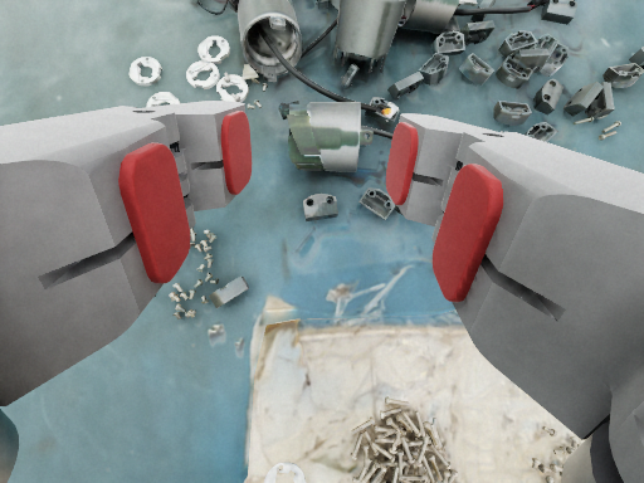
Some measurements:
Looking through the camera, the grey clamp block seen at x=566, y=10 is about 23.9 cm away.
The photo places the grey lamp housing seen at x=322, y=138 at a depth of 17.4 cm.
In camera coordinates, pixel x=447, y=450 has a depth of 17.1 cm.
The estimated depth of pixel x=374, y=27 from the camera is 19.1 cm.
The camera is separated from pixel x=13, y=453 by 4.0 cm.
